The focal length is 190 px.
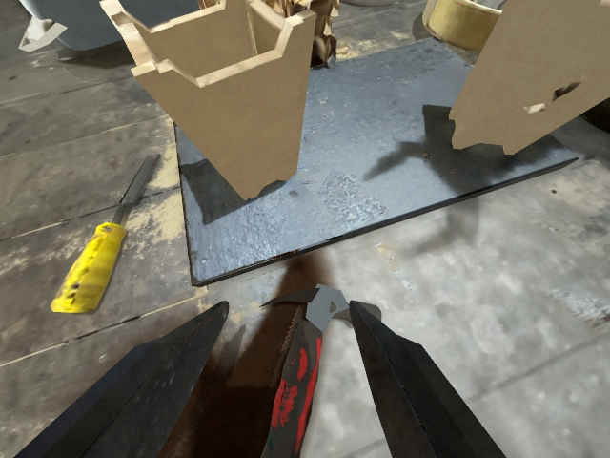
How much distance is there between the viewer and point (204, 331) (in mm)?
67

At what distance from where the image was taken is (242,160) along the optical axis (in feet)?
0.632

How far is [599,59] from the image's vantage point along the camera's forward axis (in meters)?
0.162

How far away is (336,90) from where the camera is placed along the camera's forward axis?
342 mm

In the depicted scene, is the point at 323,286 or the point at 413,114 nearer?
the point at 323,286

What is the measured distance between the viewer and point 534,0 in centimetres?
16.8

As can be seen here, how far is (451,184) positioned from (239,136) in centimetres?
27.3

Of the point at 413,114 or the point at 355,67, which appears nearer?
the point at 413,114

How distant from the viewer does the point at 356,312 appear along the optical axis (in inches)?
2.99

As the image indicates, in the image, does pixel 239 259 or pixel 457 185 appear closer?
pixel 239 259

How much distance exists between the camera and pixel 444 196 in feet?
0.827

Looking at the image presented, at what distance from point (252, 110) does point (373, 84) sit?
30.4 cm

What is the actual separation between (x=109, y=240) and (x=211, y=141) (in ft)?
0.711

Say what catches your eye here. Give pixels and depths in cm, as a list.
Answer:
- hammer [294, 397]: 16.6 cm
- wooden box [218, 52]: 18.0 cm
- chisel [91, 277]: 22.6 cm

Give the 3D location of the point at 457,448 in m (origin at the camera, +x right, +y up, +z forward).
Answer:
(0.025, -0.037, 0.032)

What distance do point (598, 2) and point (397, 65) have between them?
0.274m

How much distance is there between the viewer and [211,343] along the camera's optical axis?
0.071 m

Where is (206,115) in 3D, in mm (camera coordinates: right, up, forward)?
(-71, 81, 136)
